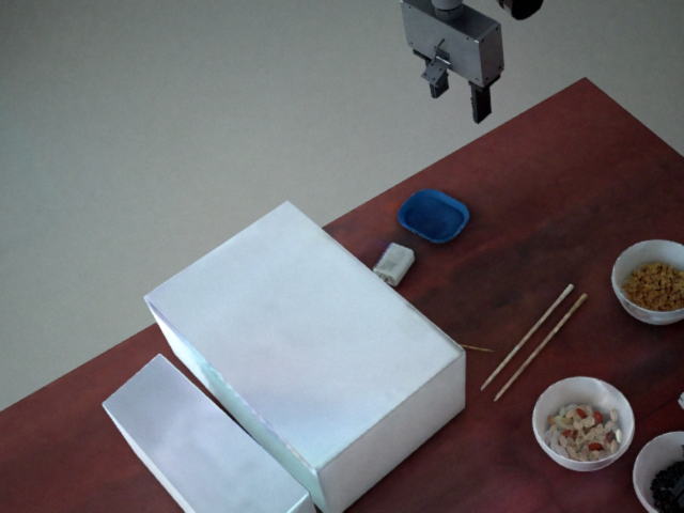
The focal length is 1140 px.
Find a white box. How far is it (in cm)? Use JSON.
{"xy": [274, 355], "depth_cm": 141.1}
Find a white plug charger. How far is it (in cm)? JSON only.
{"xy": [400, 263], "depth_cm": 161.0}
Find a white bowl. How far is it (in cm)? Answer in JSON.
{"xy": [557, 402], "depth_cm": 142.8}
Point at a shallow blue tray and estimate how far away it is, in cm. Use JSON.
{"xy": [428, 207], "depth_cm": 169.2}
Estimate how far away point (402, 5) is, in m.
1.53
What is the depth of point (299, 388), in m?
1.38
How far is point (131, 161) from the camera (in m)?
2.91
